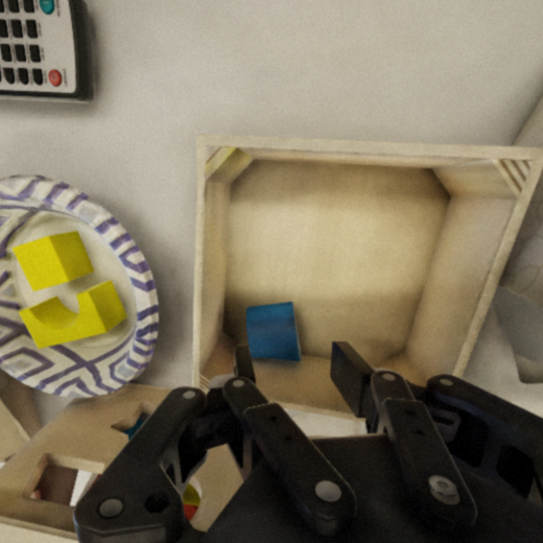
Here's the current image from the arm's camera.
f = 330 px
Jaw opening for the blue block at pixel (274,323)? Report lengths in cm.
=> Around 3.2 cm.
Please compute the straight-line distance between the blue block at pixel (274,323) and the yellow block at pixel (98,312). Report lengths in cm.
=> Around 11.5 cm.
